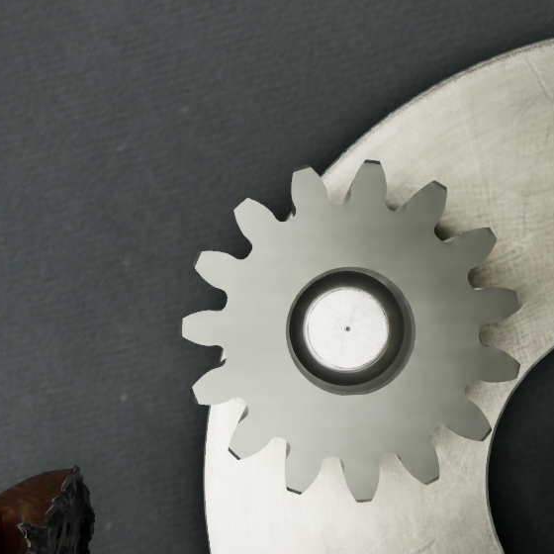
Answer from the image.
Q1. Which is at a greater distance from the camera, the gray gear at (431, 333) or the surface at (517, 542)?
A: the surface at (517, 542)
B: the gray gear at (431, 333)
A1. A: the surface at (517, 542)

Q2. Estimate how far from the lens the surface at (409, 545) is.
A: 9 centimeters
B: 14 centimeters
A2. B: 14 centimeters

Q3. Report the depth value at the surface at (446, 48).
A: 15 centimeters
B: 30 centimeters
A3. A: 15 centimeters

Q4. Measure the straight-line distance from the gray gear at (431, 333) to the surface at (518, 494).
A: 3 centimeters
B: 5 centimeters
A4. B: 5 centimeters

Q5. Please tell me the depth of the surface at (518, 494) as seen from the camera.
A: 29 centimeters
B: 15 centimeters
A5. B: 15 centimeters

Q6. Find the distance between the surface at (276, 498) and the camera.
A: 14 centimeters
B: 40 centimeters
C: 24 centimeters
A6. A: 14 centimeters

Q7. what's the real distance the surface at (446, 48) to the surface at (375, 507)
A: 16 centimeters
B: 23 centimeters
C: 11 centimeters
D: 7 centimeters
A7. D: 7 centimeters

